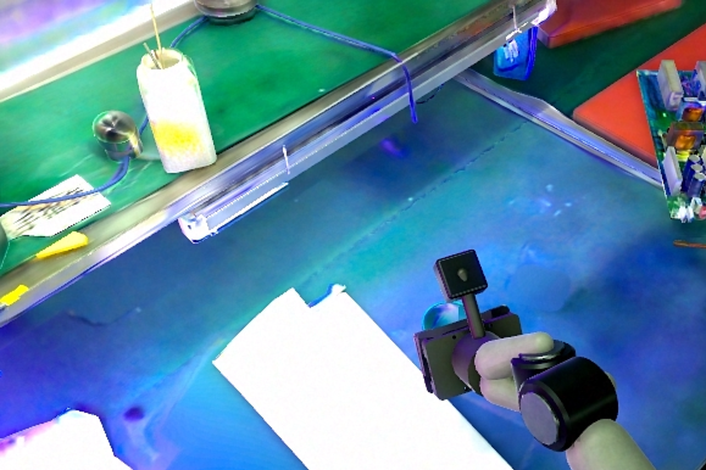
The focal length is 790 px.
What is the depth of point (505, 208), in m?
1.164
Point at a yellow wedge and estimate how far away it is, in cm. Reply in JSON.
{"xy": [72, 242], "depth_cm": 73.6}
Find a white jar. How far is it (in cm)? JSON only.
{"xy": [168, 102], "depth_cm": 73.9}
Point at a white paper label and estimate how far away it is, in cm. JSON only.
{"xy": [35, 216], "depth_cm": 76.1}
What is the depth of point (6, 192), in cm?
78.6
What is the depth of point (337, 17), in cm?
97.4
